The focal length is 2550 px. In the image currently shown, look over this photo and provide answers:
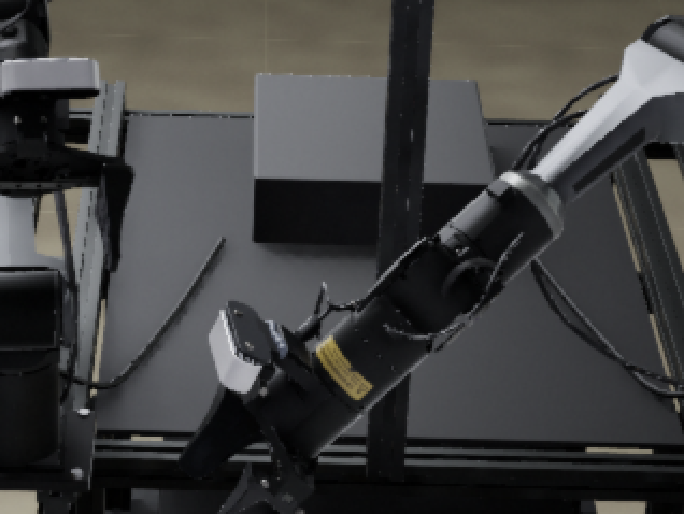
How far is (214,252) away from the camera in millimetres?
2412

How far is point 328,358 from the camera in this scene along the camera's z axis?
1729mm

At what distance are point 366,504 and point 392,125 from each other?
0.608 meters

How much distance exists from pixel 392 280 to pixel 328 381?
0.082 m

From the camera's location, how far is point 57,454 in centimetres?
200.0

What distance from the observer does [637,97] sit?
175.8cm

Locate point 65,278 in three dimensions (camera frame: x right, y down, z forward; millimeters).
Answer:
(-211, 16, 1949)

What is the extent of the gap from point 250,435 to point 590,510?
1227mm

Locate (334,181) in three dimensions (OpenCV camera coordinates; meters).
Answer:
(-0.007, -0.071, 2.421)

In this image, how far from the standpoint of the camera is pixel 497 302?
7.745ft

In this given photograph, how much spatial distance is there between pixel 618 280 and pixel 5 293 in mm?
702

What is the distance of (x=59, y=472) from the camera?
198.5 cm

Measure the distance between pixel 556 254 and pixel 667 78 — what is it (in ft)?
2.302

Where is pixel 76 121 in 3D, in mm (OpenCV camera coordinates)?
(-283, -144, 2717)

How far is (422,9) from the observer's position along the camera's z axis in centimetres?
189.6

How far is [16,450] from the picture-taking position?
1978 mm

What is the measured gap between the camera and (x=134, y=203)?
2.518m

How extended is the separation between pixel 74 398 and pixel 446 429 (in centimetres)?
31.3
